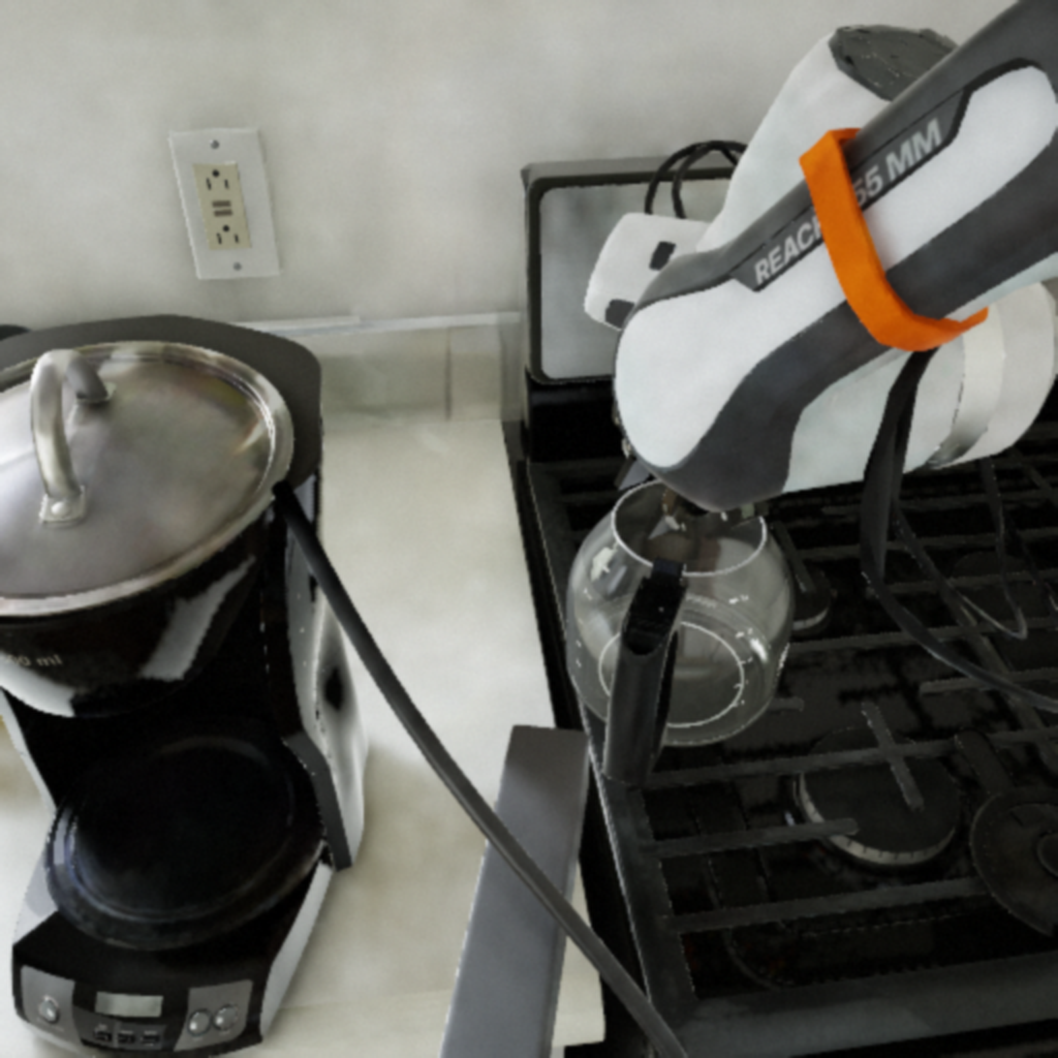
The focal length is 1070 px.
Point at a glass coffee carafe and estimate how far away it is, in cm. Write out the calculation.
Location: (730, 612)
Edge pixels: (634, 489), (720, 741)
Size in pixels = sqrt((720 - 634)^2 + (741 - 489)^2) = 266 px
Actual size: about 17.6 cm
Distance = focal length * actual size / size in pixels = 1070 * 17.6 / 266 = 70.8 cm
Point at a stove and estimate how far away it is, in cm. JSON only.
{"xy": [862, 1007], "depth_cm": 57.8}
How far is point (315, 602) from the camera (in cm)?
56.2
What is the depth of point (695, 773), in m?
0.699
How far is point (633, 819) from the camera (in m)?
0.673
